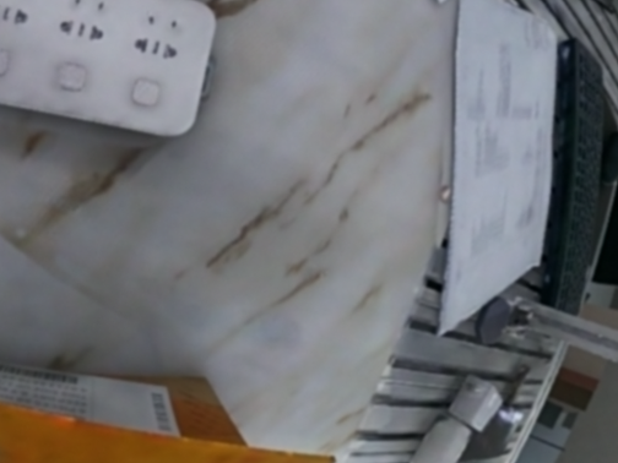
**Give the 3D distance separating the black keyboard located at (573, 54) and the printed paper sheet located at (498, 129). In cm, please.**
17.6 centimeters.

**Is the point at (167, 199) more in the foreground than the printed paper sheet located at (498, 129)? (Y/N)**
Y.

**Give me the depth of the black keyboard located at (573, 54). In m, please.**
0.452 meters.

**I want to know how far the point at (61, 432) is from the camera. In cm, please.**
11.6 centimeters.

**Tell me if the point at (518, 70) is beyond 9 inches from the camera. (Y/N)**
Y.

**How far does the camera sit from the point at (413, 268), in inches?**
15.2 inches.

